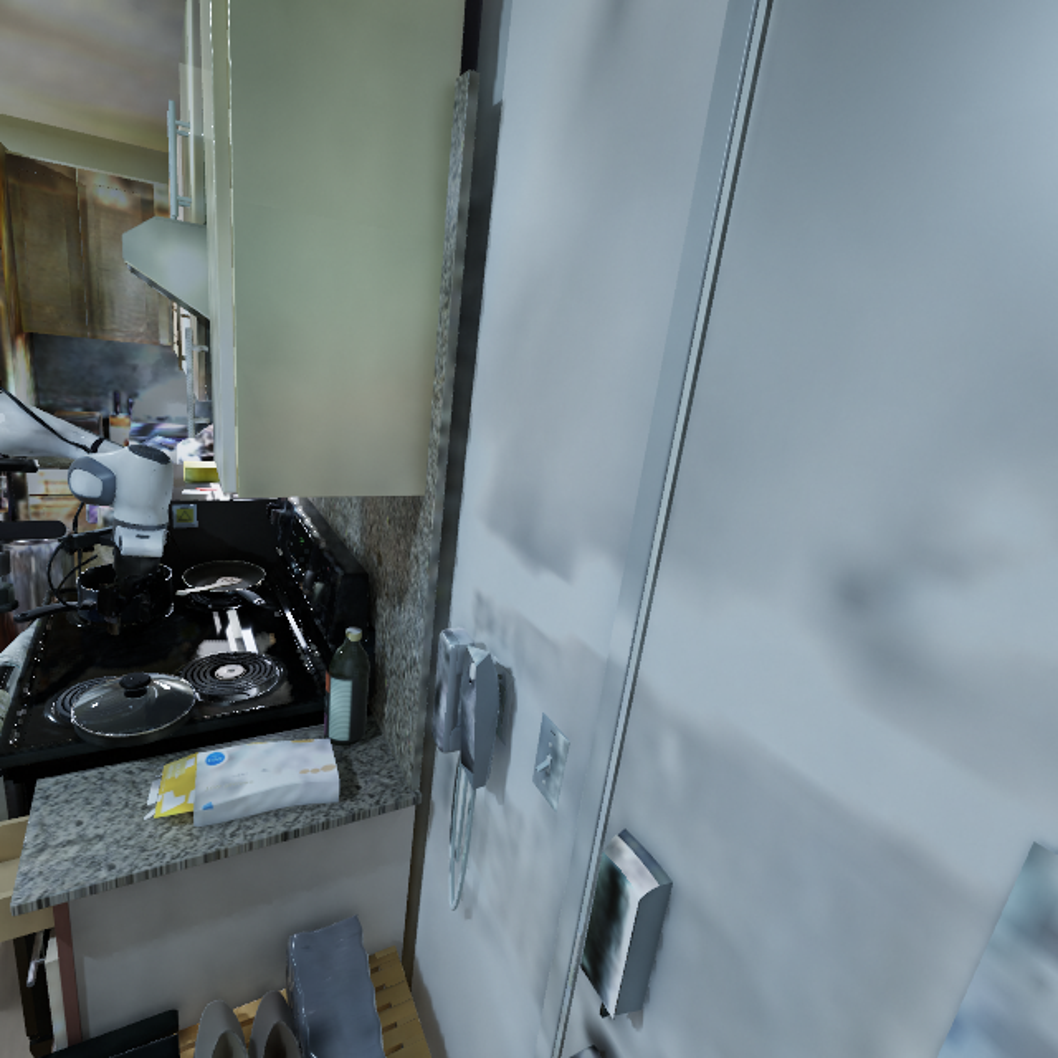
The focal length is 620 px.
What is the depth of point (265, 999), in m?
1.113
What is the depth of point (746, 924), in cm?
56.0
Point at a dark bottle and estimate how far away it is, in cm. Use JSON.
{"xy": [351, 680], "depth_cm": 125.7}
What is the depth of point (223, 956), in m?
1.125
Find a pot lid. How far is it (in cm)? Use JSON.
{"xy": [161, 705], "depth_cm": 119.2}
